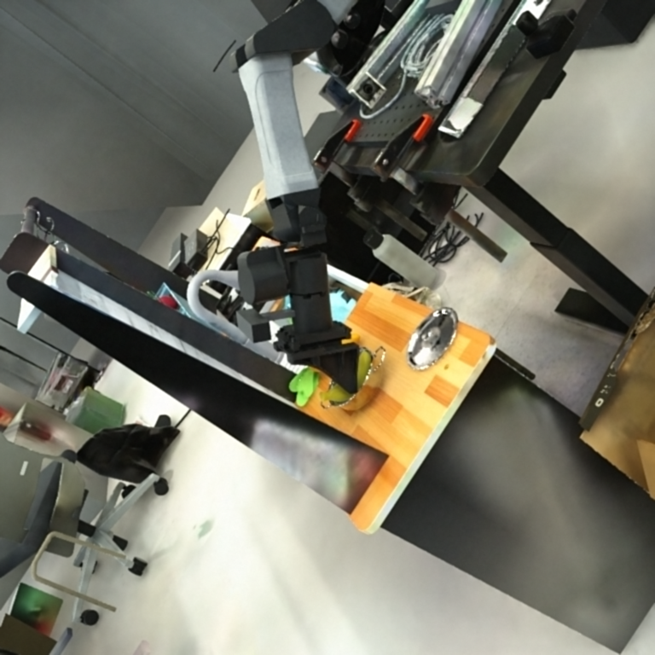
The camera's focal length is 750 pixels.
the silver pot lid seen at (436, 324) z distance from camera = 41.0 inches
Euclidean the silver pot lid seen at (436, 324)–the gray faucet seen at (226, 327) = 18.8 inches
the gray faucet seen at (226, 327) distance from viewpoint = 54.4 inches
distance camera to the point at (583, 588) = 45.0 inches
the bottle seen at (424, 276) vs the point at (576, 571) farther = The bottle seen at (424, 276)
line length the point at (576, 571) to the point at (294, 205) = 27.1 inches
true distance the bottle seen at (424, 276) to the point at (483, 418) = 50.7 inches
